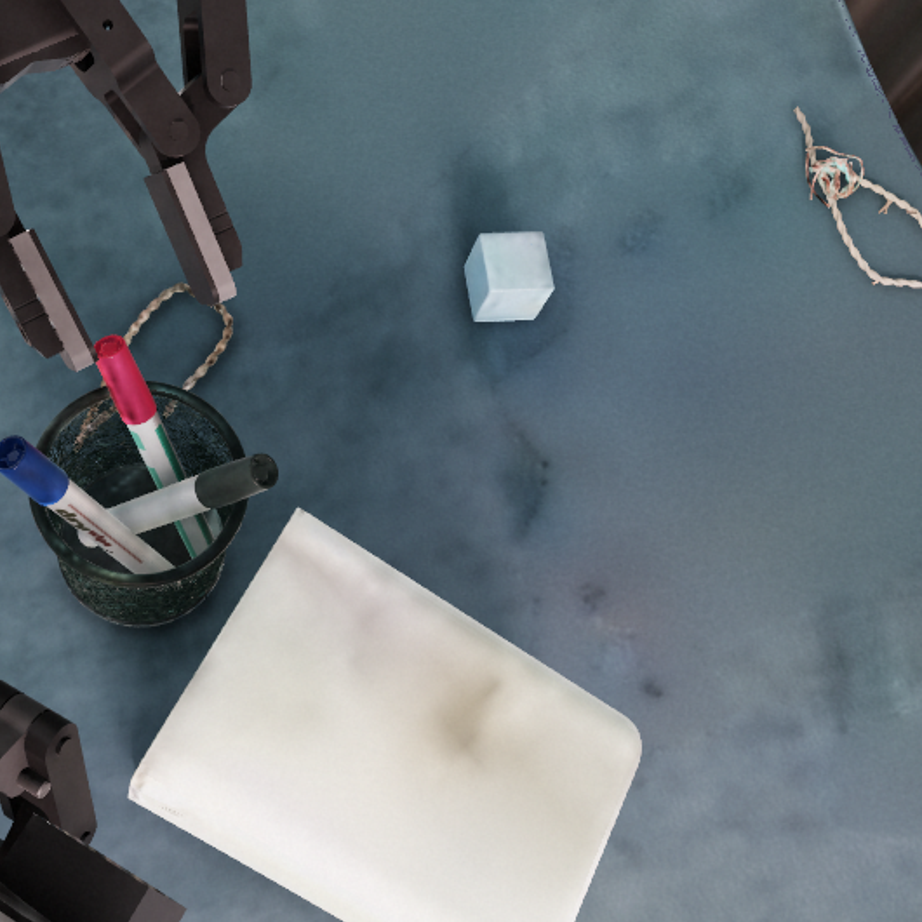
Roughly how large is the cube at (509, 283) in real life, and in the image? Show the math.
Physical size: about 4.6 cm
Edges: (507, 233), (511, 319)
Size in the image = sqrt((511 - 507)^2 + (319 - 233)^2) = 86 px
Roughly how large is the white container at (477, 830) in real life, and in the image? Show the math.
Physical size: about 15.7 cm
Edges: (209, 649), (589, 883)
Size in the image = sqrt((589 - 209)^2 + (883 - 649)^2) = 446 px
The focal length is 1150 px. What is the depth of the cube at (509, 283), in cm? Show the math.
Distance from the camera = focal length * physical size / size in the image = 1150 * 4.6 / 86 = 61.5 cm
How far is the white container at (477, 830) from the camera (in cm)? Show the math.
Distance from the camera = focal length * physical size / size in the image = 1150 * 15.7 / 446 = 40.5 cm
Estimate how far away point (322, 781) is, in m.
0.40
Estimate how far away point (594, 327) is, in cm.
62.7
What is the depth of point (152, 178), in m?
0.31
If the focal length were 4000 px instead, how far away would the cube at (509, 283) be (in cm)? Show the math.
Distance from the camera = focal length * physical size / size in the image = 4000 * 4.6 / 86 = 214.0 cm
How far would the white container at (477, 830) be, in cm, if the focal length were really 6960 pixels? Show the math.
Distance from the camera = focal length * physical size / size in the image = 6960 * 15.7 / 446 = 245.0 cm
